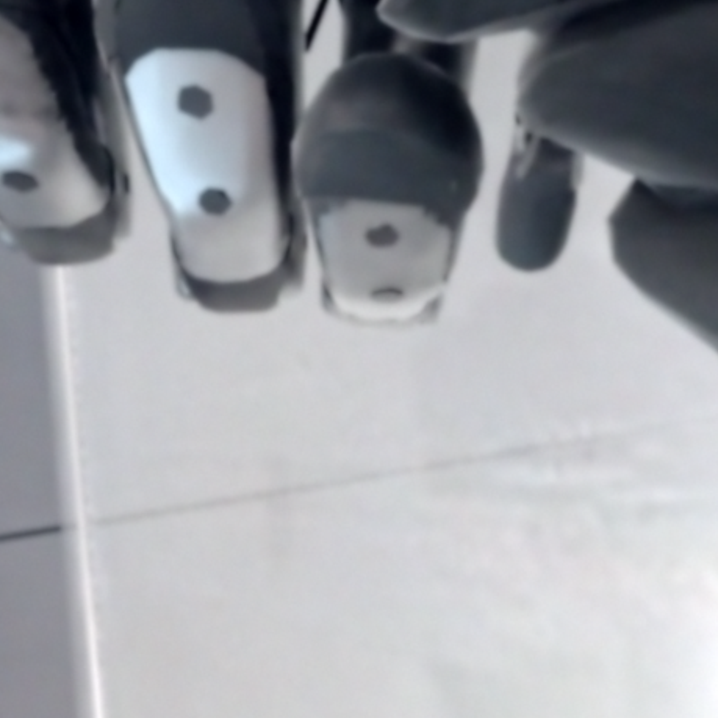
**Question:** Measure how far the surface at (27, 577) and the surface at (249, 93) are from each other.
**Answer:** 29.3 inches

**Question:** Which is the more faraway one, the surface at (484, 693) or the surface at (462, 38)?
**Answer:** the surface at (484, 693)

**Question:** Please compute the straight-line distance between the surface at (302, 83) and the surface at (462, 38).
**Answer:** 2.3 inches

**Question:** How far away does the surface at (249, 93) sit from the point where this was shot?
**Answer:** 2.4 inches

**Question:** Depth reading at the surface at (27, 577)?
**Answer:** 28.7 inches

**Question:** How far is the surface at (111, 656) from the surface at (484, 693)?
**Answer:** 9.5 inches

